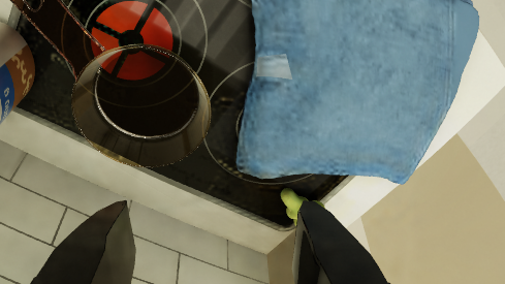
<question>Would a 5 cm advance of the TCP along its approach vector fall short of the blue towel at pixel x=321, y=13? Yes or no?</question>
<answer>Yes</answer>
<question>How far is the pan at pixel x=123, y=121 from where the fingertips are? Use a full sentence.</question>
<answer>The straight-line distance between the gripper tips and the pan at pixel x=123, y=121 is 14.5 cm.</answer>
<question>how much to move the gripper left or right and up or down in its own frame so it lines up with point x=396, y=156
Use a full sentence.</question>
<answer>It's 13.4 cm to the right and 2.3 cm down in the gripper's frame.</answer>
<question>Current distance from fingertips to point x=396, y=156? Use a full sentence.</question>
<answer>Measured at the fingertips, my distance to point x=396, y=156 is 19.0 cm.</answer>
